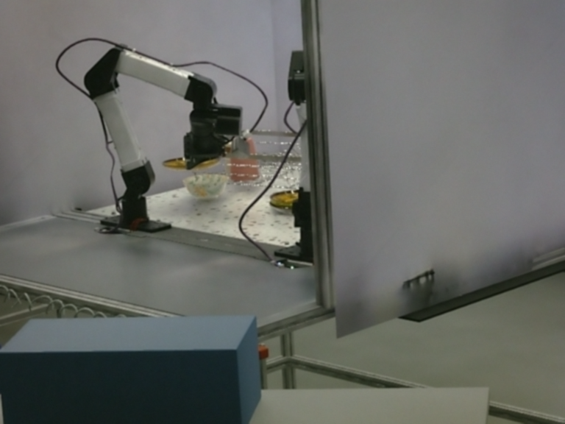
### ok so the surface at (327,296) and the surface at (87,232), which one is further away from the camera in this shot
surface at (87,232)

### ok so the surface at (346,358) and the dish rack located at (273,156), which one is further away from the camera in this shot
surface at (346,358)

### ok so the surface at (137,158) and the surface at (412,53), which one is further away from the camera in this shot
surface at (137,158)

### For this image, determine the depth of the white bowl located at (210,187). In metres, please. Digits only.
4.56

